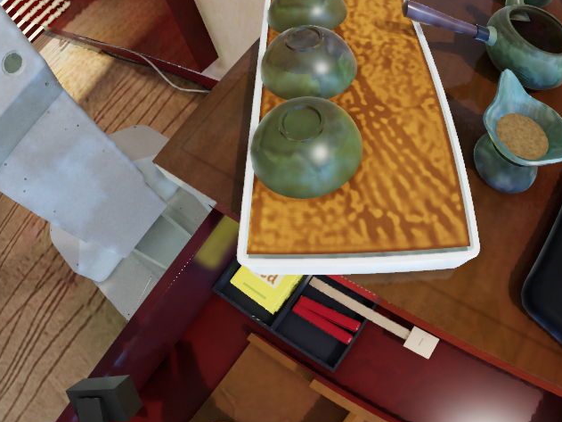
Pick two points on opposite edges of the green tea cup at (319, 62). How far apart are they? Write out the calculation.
Physical size ≈ 7.7 cm
Edges: (261, 62), (356, 62)
Size in pixels = 356 − 261 = 95 px
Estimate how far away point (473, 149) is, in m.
0.239
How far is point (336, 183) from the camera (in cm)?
21.7
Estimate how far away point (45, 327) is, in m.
1.159
